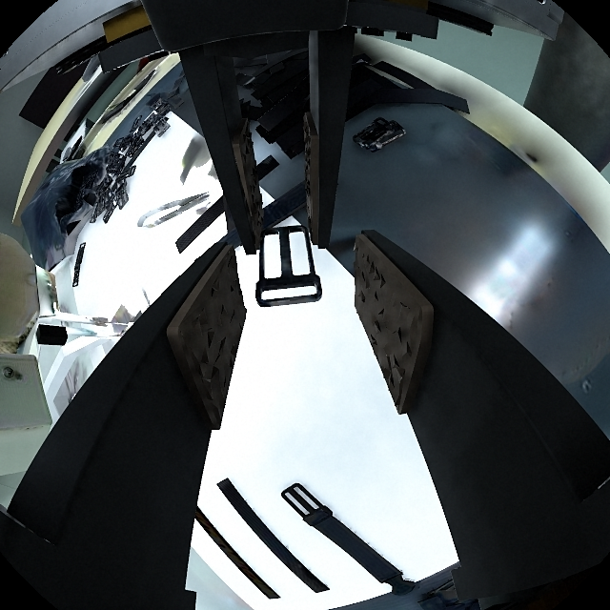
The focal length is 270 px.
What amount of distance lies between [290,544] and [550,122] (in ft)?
1.745

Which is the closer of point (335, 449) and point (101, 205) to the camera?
point (335, 449)

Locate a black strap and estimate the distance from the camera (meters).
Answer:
(359,90), 0.184 meters

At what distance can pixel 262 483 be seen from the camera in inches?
7.02

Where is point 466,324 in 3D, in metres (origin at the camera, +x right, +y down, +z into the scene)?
(0.021, 0.003, 0.031)

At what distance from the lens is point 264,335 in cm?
19.4

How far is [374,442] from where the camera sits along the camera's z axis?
15.8 centimetres

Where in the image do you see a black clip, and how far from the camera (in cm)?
(280, 281), 9.0 cm

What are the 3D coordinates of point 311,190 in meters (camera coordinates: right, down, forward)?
(0.002, -0.037, 0.081)

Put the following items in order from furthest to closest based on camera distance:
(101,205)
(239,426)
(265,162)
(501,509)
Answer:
(101,205), (265,162), (239,426), (501,509)

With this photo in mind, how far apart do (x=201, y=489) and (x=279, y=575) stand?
0.113 m

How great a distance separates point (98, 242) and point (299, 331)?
1.100ft

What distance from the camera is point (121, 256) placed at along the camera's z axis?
0.897 ft

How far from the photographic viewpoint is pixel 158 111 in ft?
1.003

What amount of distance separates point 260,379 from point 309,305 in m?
0.065

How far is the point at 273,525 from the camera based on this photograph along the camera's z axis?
0.170 metres

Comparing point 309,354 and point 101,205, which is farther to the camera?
point 101,205

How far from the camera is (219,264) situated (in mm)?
60

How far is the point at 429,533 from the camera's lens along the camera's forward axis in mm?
131
